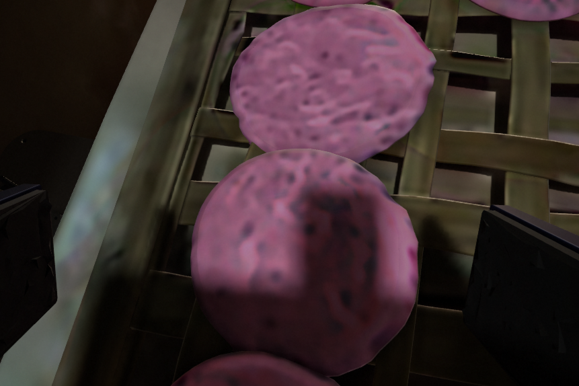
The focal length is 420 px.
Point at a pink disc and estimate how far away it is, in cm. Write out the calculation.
Position in the image: (299, 65)
Endpoints: (232, 67), (429, 92)
Span in the image = √((429 − 232)² + (92 − 67)²) = 199 px
Physical span ≈ 8.2 cm
Distance from the camera = focal length × physical span / span in the image = 420 × 8.2 / 199 = 17.3 cm
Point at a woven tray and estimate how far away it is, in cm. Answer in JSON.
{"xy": [173, 142], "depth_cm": 17.3}
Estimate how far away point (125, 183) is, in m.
0.170
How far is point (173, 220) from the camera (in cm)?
16.7
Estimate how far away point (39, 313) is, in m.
0.085
